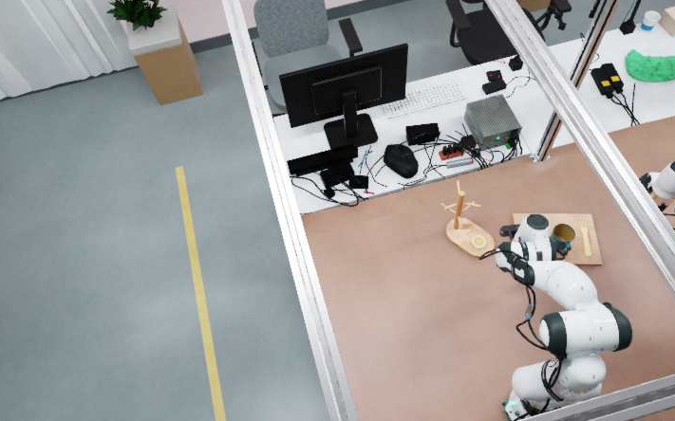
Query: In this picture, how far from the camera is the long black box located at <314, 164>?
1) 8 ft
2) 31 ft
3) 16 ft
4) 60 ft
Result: 1
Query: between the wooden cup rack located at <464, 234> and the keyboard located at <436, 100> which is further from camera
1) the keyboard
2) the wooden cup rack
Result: 1
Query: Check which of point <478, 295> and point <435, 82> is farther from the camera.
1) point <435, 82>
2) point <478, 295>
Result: 1
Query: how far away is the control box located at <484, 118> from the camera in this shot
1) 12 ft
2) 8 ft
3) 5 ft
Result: 2
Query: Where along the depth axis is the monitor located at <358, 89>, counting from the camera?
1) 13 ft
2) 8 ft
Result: 2
